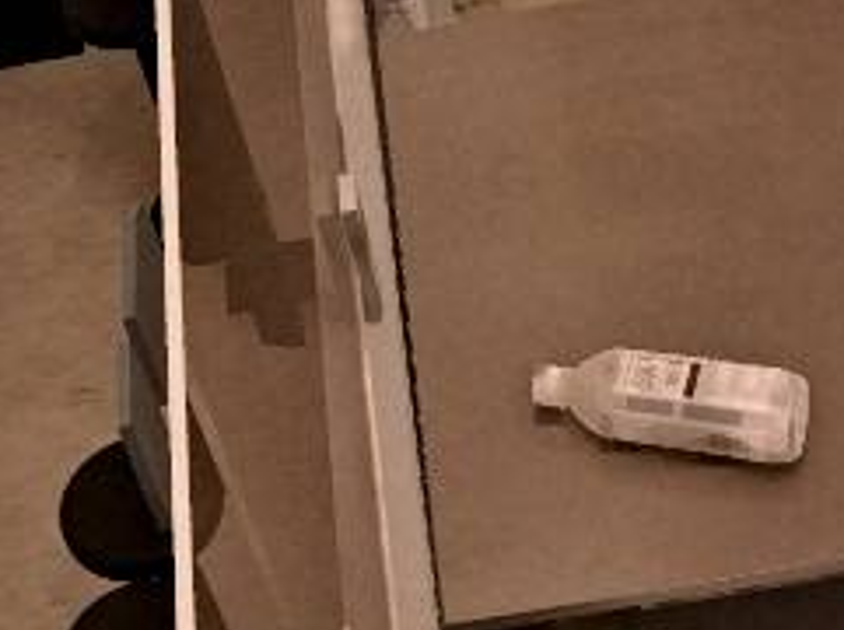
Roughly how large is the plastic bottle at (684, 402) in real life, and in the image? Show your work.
Actual size: about 20.5 cm
Edge pixels: (532, 381), (805, 420)
Size in the image = sqrt((805 - 532)^2 + (420 - 381)^2) = 276 px
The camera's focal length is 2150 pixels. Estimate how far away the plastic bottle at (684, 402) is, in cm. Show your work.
Distance = focal length * actual size / size in the image = 2150 * 20.5 / 276 = 159.7 cm
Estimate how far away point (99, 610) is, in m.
2.11
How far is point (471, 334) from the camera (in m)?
1.72
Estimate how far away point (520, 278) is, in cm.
174.1
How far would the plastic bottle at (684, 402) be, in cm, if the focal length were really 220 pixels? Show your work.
Distance = focal length * actual size / size in the image = 220 * 20.5 / 276 = 16.3 cm
